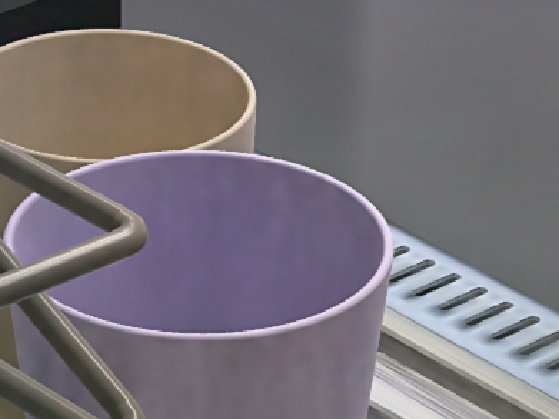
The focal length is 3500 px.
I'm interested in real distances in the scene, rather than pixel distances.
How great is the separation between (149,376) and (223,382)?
16 mm

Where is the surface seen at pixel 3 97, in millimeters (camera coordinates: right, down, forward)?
(-73, -30, 930)

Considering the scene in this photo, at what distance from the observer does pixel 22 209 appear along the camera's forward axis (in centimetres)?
79.7

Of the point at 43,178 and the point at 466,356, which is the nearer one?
the point at 43,178

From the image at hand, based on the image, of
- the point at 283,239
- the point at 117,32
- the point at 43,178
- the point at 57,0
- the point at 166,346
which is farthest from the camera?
the point at 57,0

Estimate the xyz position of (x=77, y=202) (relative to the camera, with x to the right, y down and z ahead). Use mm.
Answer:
(-33, -1, 572)

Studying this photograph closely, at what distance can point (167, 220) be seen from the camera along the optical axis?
0.830 m

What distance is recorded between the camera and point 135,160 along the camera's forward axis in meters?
0.821

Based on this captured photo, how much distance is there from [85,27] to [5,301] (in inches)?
24.78

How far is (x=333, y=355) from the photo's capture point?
767mm

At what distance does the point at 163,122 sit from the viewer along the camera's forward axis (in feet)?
3.098

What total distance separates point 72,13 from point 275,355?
0.424 metres

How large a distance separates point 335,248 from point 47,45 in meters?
0.148

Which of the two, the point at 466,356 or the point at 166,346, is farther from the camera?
the point at 466,356

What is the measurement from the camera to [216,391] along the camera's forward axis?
75.7cm

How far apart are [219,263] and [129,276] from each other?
0.022 meters

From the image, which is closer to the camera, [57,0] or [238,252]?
[238,252]

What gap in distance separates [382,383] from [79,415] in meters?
0.324

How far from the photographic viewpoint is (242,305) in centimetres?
83.7

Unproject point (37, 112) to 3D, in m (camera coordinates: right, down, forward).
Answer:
(-0.065, -0.026, 0.940)

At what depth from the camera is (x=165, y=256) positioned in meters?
0.833

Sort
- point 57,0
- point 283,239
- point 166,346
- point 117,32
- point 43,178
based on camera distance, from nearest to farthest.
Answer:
1. point 43,178
2. point 166,346
3. point 283,239
4. point 117,32
5. point 57,0

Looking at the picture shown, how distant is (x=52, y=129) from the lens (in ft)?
3.098
